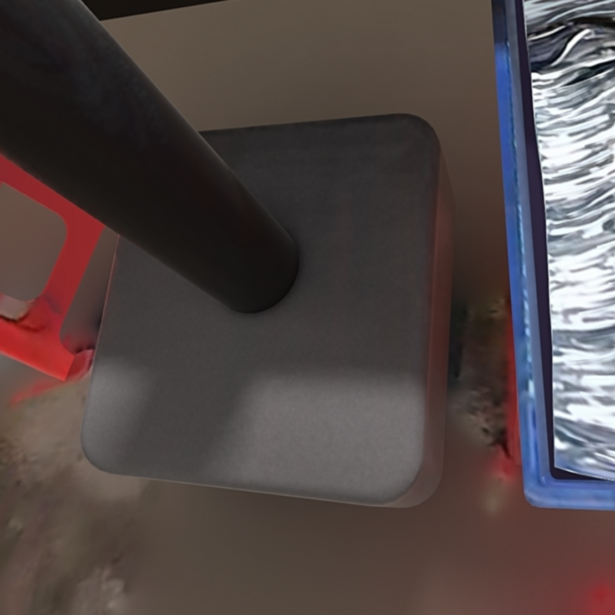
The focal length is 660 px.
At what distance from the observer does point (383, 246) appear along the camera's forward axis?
0.847 m

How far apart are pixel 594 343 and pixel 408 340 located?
310 millimetres

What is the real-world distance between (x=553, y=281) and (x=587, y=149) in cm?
12.0

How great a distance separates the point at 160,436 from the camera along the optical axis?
87.0cm

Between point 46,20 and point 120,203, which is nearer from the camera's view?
point 46,20

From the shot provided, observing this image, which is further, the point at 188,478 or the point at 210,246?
the point at 188,478

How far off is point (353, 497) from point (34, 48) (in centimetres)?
57.4

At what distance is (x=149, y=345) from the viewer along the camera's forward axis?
915mm

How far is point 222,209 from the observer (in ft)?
2.192

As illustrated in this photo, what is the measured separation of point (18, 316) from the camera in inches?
44.85

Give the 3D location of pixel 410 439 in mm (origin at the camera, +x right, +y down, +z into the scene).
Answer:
(119, 153, 770)

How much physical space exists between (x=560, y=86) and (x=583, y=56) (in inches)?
1.13

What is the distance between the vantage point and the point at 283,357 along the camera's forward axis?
2.778 feet

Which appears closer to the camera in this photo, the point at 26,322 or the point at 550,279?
the point at 550,279

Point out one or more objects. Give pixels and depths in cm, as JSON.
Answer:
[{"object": "shiny strips", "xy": [611, 298], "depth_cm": 51.2}]

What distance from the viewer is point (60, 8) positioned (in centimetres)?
43.4

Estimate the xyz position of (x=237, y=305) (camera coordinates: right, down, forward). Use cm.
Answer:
(-9.0, -0.3, 84.7)

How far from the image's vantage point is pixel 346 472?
2.561 feet
